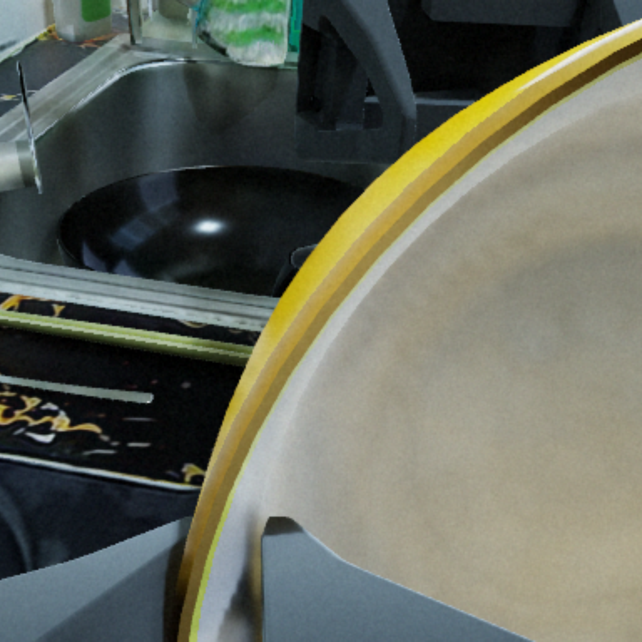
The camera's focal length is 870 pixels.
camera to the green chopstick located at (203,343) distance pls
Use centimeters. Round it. 46 cm.
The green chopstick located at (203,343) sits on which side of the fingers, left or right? Left.
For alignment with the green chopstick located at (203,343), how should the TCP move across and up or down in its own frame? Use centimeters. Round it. Left by 5 cm and down by 7 cm.
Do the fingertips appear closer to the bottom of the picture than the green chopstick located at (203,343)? Yes.
